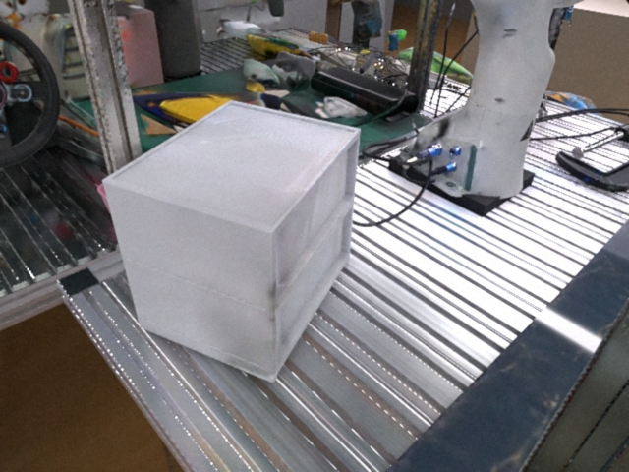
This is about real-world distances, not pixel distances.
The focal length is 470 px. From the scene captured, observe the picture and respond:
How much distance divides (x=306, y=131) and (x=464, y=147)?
0.339 metres

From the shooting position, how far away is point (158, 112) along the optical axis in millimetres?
1097

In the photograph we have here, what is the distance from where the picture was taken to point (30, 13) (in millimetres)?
1269

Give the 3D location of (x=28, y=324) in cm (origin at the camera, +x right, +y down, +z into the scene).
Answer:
(-91.0, 28.3, 150.6)

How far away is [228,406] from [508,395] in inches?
11.63

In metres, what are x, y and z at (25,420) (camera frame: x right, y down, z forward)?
(-0.761, 0.485, 1.247)

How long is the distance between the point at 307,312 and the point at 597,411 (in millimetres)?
435

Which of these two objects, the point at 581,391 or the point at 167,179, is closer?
the point at 581,391

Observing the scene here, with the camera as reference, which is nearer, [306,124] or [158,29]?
[306,124]

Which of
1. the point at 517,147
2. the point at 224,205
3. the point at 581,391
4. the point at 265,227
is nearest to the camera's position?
the point at 581,391

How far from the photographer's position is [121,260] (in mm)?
654

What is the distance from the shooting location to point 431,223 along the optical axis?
75.8 centimetres

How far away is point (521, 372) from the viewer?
20.81 inches

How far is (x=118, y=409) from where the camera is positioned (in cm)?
128.5

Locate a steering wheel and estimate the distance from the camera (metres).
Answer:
(39, 132), 0.890 metres

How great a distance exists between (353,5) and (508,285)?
159.9 centimetres

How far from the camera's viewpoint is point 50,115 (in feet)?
2.960

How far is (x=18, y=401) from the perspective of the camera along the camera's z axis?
129.0cm
